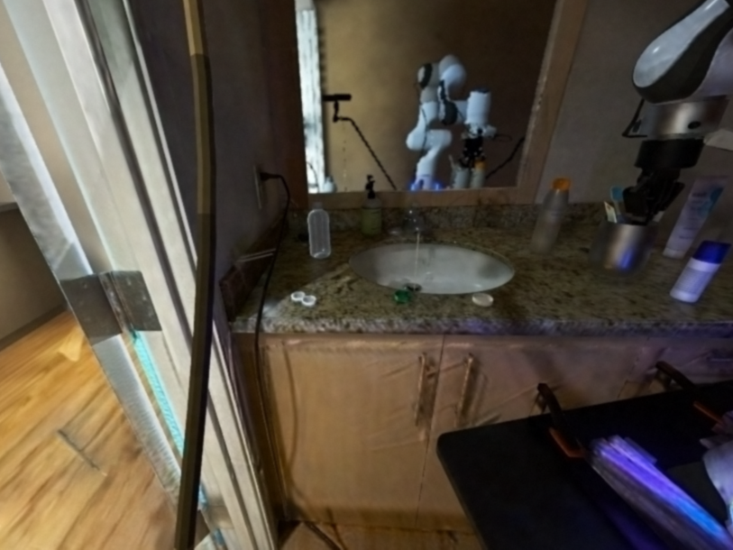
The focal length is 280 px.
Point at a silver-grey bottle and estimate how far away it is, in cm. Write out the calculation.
Position in the image: (545, 227)
Endpoints: (538, 253), (559, 190)
Apparent span = √((559 − 538)² + (253 − 190)²) = 66 px
Actual span ≈ 17.0 cm
Depth = focal length × actual span ÷ apparent span = 280 × 17.0 ÷ 66 = 72.1 cm
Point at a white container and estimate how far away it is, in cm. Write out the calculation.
Position in the image: (693, 285)
Endpoints: (680, 300), (704, 262)
Apparent span = √((704 − 680)² + (300 − 262)²) = 45 px
Actual span ≈ 8.0 cm
Depth = focal length × actual span ÷ apparent span = 280 × 8.0 ÷ 45 = 49.8 cm
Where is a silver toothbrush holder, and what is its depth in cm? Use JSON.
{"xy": [628, 247], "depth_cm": 51.5}
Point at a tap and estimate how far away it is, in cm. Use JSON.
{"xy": [410, 224], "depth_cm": 89.0}
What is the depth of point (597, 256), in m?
0.56
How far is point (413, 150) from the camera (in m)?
0.91
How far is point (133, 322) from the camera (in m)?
0.50
